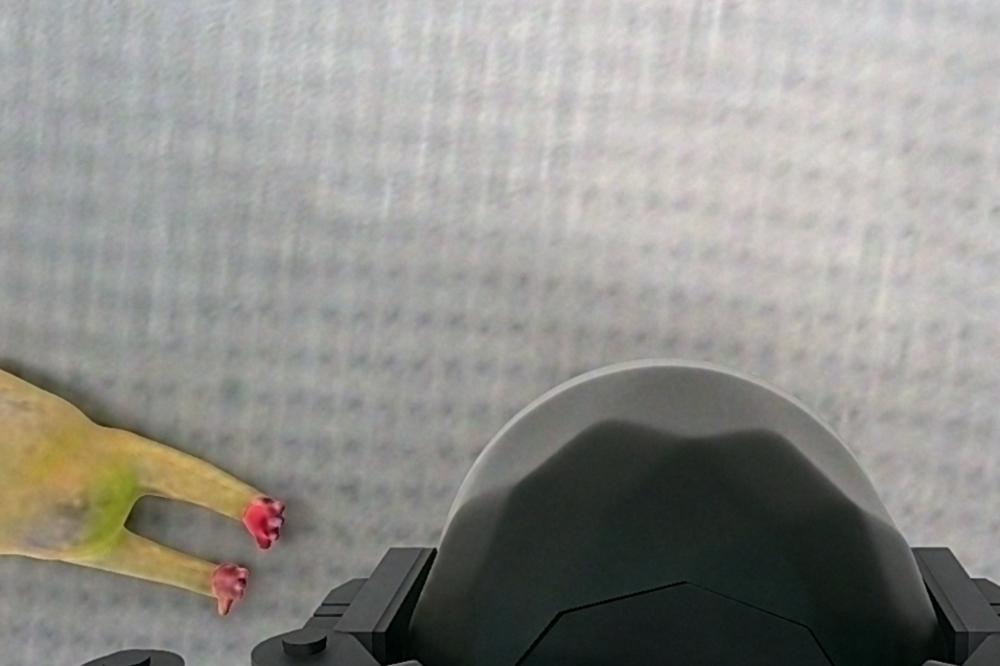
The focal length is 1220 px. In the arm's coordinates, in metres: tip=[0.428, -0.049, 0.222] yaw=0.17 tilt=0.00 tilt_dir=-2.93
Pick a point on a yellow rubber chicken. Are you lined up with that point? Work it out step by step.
Yellow rubber chicken: pixel (46, 494)
Where the gripper would land: (669, 432)
Error right in the image ≈ -0.147 m
Error up in the image ≈ -0.008 m
Image right, in the arm's axes = (cos(yaw), sin(yaw)) = (cos(0.17), sin(0.17)) = (0.986, 0.169)
Image up, in the arm's axes = (-sin(yaw), cos(yaw)) = (-0.169, 0.986)
Move = error right × image right + error up × image up = -0.147 × (0.986, 0.169) + (-0.008) × (-0.169, 0.986) = (-0.144, -0.033) m
New position = tip + move = (0.428, -0.049) + (-0.144, -0.033) = (0.284, -0.082) m
Distance to move = √((-0.144)² + (-0.033)²) = 0.148 m
Lined up (within 0.02 m)? 0.148 ≥ 0.02, so no
